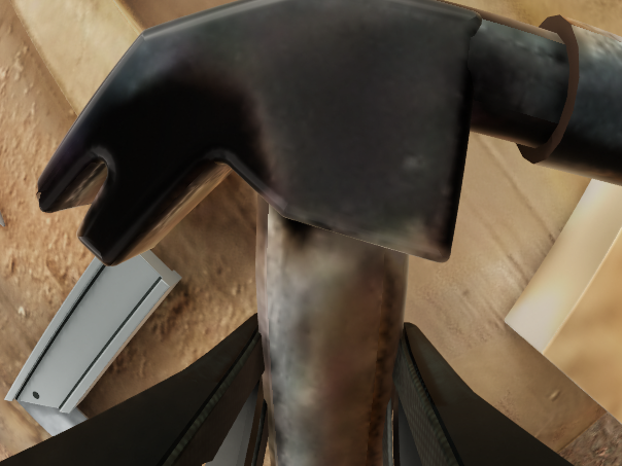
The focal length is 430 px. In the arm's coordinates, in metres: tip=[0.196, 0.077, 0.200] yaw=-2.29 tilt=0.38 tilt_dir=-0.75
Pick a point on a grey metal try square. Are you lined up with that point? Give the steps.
Grey metal try square: pixel (60, 362)
Spot straight below the gripper: (335, 253)
Gap right in the picture ≈ -0.156 m
Gap up in the picture ≈ -0.077 m
Picture right, in the arm's axes = (cos(yaw), sin(yaw)) = (cos(-2.29), sin(-2.29)) = (-0.659, -0.752)
Picture up, in the arm's axes = (-sin(yaw), cos(yaw)) = (0.752, -0.659)
Move = gap right * picture right + gap up * picture up = -0.156 * (-0.659, -0.752) + (-0.077) * (0.752, -0.659) = (0.045, 0.168) m
New position = tip + move = (0.196, 0.077) + (0.045, 0.168) = (0.241, 0.245) m
Distance to move = sqrt(0.045^2 + 0.168^2) = 0.174 m
Lined up (within 0.02 m)? 0.174 >= 0.02, so no
